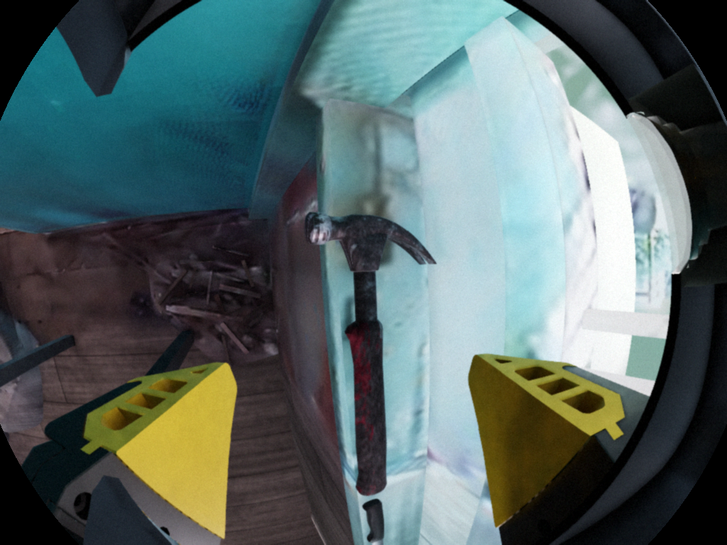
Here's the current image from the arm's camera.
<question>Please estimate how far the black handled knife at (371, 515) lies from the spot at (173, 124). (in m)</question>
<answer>0.607m</answer>
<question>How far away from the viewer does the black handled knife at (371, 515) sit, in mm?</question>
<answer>259mm</answer>
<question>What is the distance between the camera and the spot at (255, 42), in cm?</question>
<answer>17.9cm</answer>
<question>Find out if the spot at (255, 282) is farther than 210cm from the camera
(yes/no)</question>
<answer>no</answer>
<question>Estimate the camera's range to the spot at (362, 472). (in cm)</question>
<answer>24.7cm</answer>
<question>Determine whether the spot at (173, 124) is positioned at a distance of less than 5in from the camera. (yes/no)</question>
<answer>no</answer>
